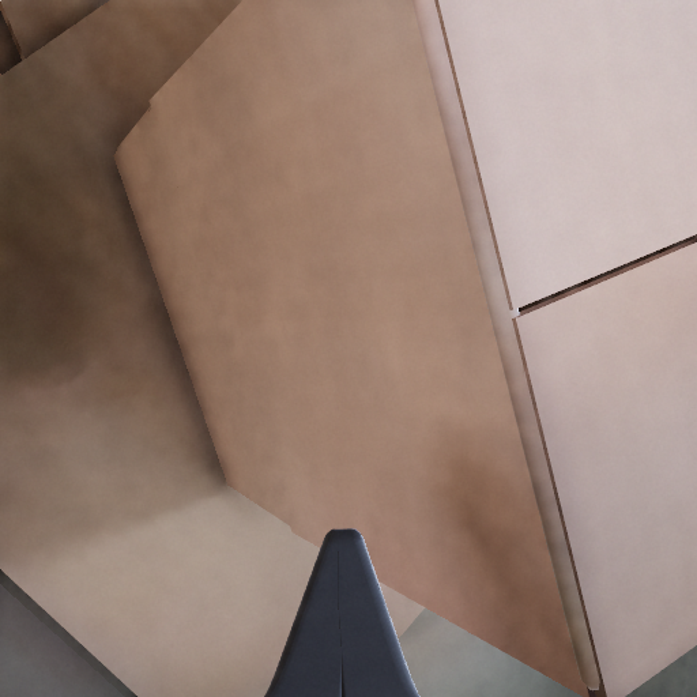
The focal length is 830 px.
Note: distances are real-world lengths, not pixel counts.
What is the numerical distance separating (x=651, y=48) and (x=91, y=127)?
0.20 m

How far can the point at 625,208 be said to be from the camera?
4.98 inches

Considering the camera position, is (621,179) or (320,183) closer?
(621,179)

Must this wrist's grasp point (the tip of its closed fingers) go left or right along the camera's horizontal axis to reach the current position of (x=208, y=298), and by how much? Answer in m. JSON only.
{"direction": "left", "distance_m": 0.039}

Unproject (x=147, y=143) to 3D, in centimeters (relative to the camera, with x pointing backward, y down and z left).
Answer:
(-23.9, -5.9, 5.7)

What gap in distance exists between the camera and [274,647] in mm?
312

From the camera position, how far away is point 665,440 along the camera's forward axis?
134mm

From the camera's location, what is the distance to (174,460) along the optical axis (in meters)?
0.29

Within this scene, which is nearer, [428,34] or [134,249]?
[428,34]

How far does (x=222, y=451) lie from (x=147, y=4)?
156 mm

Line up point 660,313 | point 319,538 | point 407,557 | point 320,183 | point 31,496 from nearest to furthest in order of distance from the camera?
point 660,313 < point 320,183 < point 407,557 < point 319,538 < point 31,496

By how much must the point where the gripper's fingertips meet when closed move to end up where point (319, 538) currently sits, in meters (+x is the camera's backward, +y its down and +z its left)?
(-0.102, 0.021, 0.007)

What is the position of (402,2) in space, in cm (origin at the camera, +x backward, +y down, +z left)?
(-11.4, -4.7, -0.7)

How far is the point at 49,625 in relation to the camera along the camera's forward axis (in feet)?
1.02

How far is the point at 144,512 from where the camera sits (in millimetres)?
290

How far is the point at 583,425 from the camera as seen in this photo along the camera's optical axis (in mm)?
125

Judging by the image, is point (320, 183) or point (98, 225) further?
point (98, 225)

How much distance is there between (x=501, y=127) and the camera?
115 millimetres

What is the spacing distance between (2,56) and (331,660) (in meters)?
0.26

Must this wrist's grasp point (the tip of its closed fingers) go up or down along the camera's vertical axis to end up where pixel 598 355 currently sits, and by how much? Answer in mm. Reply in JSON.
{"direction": "up", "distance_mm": 29}

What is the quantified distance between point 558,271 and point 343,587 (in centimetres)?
5.4

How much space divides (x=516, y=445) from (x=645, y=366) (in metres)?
0.02

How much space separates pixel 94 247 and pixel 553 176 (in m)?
0.20

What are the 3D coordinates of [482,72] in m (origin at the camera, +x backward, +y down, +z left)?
(-0.113, -0.037, -0.018)

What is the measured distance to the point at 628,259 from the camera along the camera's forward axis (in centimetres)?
12.7

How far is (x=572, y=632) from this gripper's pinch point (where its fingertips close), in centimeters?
3.9

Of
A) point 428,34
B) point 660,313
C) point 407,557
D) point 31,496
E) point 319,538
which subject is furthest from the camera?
point 31,496
